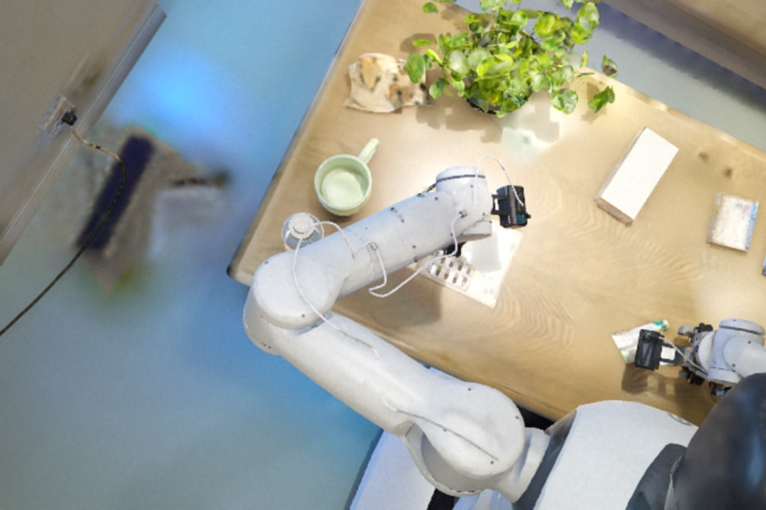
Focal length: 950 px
For the log: distance between the white box seen at (x=630, y=200) and the white printed paper sheet seen at (x=488, y=291)?
0.3 m
would the white box seen at (x=630, y=200) be more than 0.06 m across
[A] Yes
[B] No
A
